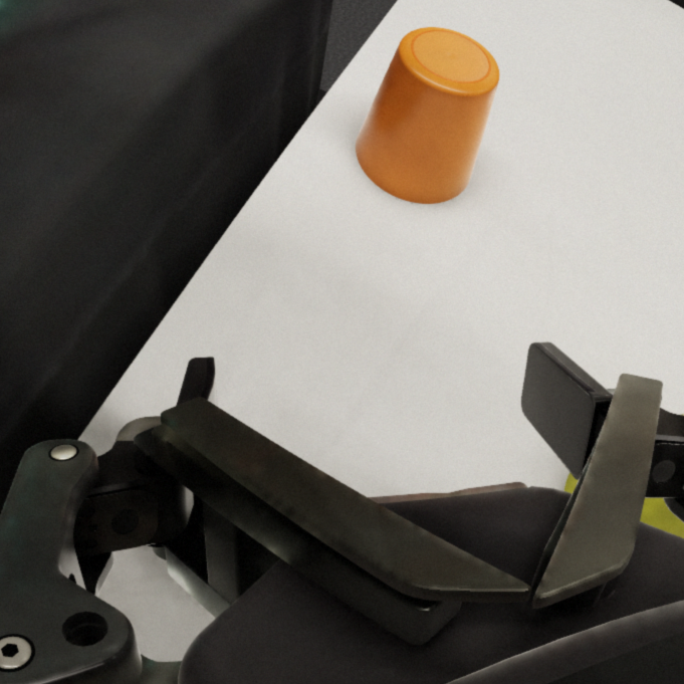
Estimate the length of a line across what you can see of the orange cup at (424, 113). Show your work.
Actual size ≈ 6.5 cm
Edges: (376, 94), (482, 136)
Size in the image = √((482 - 376)² + (136 - 94)²) = 114 px
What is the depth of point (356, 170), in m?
0.37
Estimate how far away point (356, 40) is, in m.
1.61
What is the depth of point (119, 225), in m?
0.33
